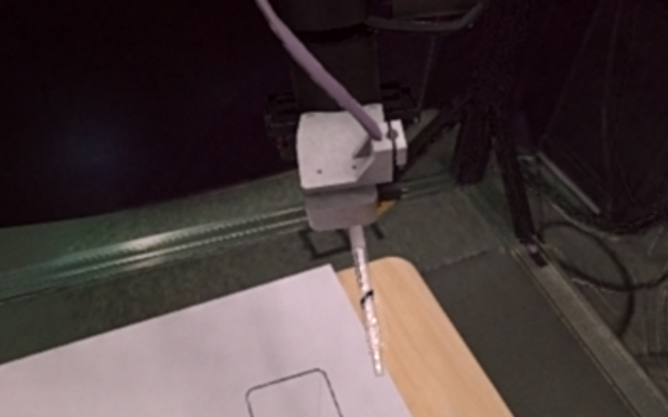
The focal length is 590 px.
Camera-to-point (483, 389) range? Reply in plain English.
=> The camera is 56.7 centimeters from point (483, 389).
Camera-to-point (169, 91) range? Reply in plain English.
=> The camera is 142.8 centimeters from point (169, 91).
Camera-to-point (557, 95) range? Reply in plain English.
=> The camera is 169.4 centimeters from point (557, 95).
Camera-to-white pen seen at (371, 308) range? Reply in plain English.
=> The camera is 42.1 centimeters from the white pen seen at (371, 308).
Camera-to-point (436, 226) range? Reply in plain English.
=> The camera is 163.2 centimeters from point (436, 226).
